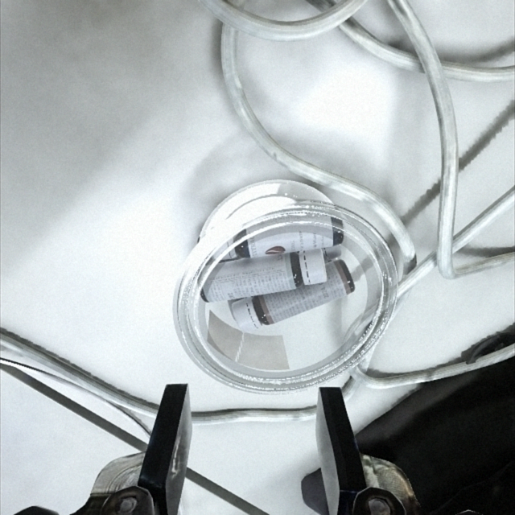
**fingertips to the clear plastic container at column 303, row 191, forward component along the gripper's axis only?**
Approximately 14.5 centimetres.

**Which direction, left or right, aligns the end effector with the clear plastic container at column 303, row 191?**
Right, no doubt.

**Should the end effector go left or right so it's aligned with the spot at column 458, row 71?**
Hmm, right.

**What distance is the tangled cables at column 234, row 10 from the robot's fingertips?**
I'd put it at 15.7 centimetres.

**State the lateral offset of the spot at column 227, row 477 with respect to the gripper tips.**
Looks like 2.7 centimetres left.

**From the wrist camera view, how far is the spot at column 319, row 97 from the fingertips?**
Around 19.7 centimetres, I'd say.

